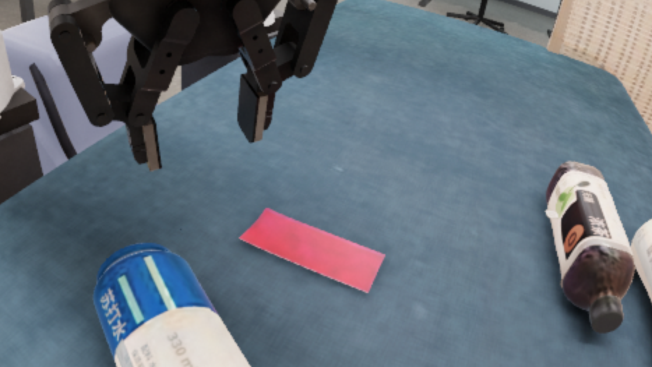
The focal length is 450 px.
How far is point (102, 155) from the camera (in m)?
0.435
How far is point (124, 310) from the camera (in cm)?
21.7
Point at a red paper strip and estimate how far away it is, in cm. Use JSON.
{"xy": [358, 268], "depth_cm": 33.1}
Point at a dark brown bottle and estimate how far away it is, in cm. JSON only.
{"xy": [577, 189], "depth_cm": 34.5}
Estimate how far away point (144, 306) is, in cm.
21.6
